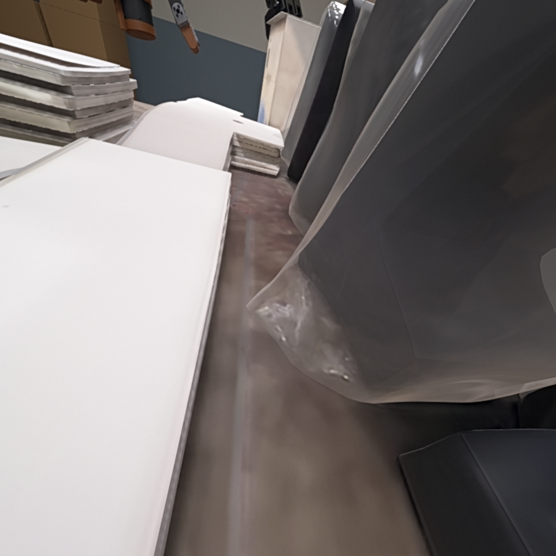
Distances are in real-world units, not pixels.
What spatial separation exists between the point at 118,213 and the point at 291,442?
0.385 feet

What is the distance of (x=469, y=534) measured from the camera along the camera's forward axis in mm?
51

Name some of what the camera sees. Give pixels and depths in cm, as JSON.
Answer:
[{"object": "white slab", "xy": [46, 51], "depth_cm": 17.1}]

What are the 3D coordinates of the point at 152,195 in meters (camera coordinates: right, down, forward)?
(-0.067, -0.044, 0.116)

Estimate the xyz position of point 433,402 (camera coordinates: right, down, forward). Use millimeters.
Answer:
(68, 55, 96)

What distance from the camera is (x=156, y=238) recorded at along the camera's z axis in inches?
3.67

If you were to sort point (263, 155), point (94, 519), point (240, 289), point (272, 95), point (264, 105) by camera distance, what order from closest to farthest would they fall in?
point (94, 519) < point (240, 289) < point (263, 155) < point (272, 95) < point (264, 105)

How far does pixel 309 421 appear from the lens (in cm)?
8.0

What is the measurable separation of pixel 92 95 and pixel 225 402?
238 mm

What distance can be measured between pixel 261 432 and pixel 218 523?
0.023m

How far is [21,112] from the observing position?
0.476ft

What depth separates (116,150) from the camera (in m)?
0.142

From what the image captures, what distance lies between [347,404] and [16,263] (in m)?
0.125

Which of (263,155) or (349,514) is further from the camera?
(263,155)

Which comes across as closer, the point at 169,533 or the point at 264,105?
the point at 169,533

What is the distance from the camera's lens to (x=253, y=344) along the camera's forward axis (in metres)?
0.097

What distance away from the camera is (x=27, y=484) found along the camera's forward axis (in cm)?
3.8

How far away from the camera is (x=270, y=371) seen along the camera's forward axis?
90 mm
